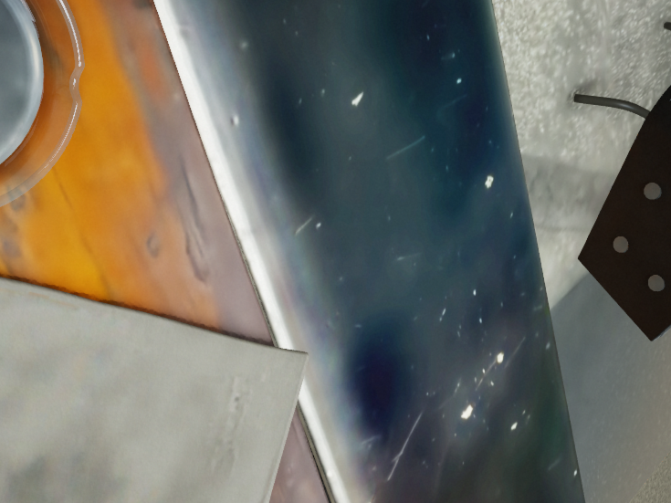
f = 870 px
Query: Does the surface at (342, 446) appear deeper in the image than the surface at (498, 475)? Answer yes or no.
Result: No.
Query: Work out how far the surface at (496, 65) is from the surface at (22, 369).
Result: Approx. 28.1 inches.
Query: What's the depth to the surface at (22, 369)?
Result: Approx. 14.8 inches.
